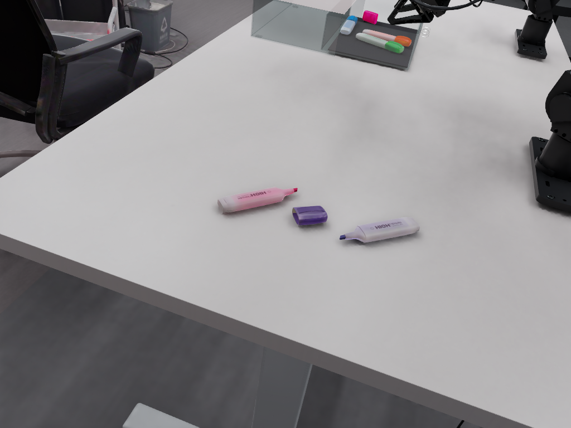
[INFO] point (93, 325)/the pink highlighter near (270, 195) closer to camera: the pink highlighter near (270, 195)
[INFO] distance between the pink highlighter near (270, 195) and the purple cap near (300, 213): 0.050m
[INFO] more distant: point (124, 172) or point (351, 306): point (124, 172)
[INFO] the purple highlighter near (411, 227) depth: 0.597m
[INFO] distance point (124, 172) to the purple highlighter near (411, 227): 0.376m
